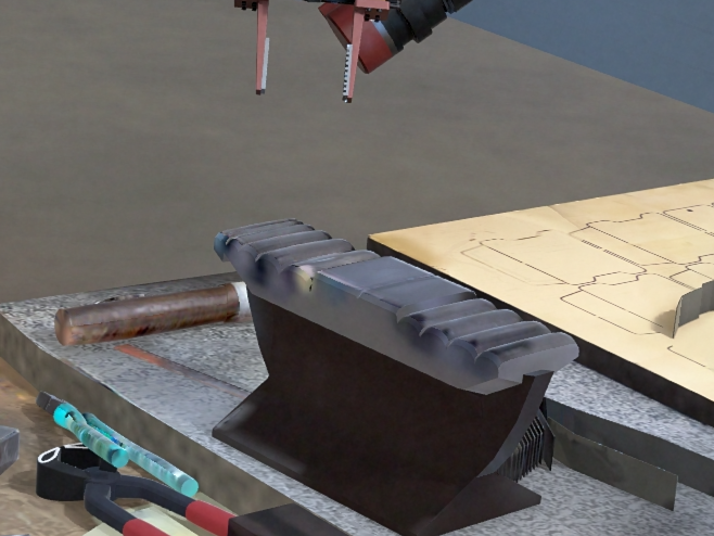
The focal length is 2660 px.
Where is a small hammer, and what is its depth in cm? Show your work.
Location: (131, 314)
Endpoints: (149, 296), (155, 334)
Span in the image = sqrt((155 - 149)**2 + (334 - 296)**2) = 38 px
True span ~ 2.6 cm
Depth = focal length * true span / span in the image = 2660 * 2.6 / 38 = 182.0 cm
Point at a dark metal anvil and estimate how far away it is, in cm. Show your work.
Location: (360, 339)
Endpoints: (324, 495), (420, 269)
Span in the image = sqrt((420 - 324)**2 + (495 - 269)**2) = 246 px
True span ~ 15.1 cm
Depth = focal length * true span / span in the image = 2660 * 15.1 / 246 = 163.3 cm
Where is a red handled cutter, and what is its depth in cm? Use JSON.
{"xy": [85, 470], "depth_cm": 164.9}
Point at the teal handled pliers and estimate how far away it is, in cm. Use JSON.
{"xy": [88, 433], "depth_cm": 166.1}
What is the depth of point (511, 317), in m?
1.594
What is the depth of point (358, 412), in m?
1.649
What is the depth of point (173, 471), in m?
1.675
